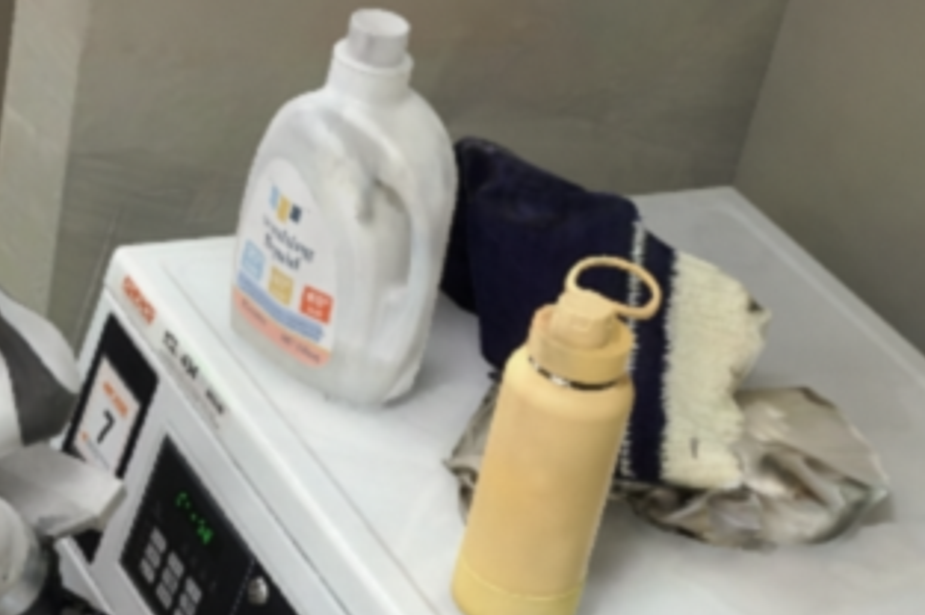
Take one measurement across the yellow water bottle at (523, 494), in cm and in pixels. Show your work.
Real size ≈ 9.0 cm
Edge pixels: (476, 482), (601, 514)
Size in the image = sqrt((601 - 476)^2 + (514 - 482)^2) = 129 px
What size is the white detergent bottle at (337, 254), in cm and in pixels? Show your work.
Real size ≈ 26.8 cm
Edge pixels: (308, 386), (379, 68)
Size in the image = sqrt((379 - 308)^2 + (386 - 68)^2) = 326 px
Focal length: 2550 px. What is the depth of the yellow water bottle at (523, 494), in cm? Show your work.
Depth = focal length * real size / size in the image = 2550 * 9.0 / 129 = 177.9 cm
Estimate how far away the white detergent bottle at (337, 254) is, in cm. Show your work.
Depth = focal length * real size / size in the image = 2550 * 26.8 / 326 = 209.6 cm
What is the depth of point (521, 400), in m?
1.737
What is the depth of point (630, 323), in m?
1.987
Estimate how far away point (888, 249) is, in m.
2.481
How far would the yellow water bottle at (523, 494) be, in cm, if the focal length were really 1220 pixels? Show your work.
Depth = focal length * real size / size in the image = 1220 * 9.0 / 129 = 85.1 cm
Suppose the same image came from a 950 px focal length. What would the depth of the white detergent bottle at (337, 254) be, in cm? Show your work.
Depth = focal length * real size / size in the image = 950 * 26.8 / 326 = 78.1 cm
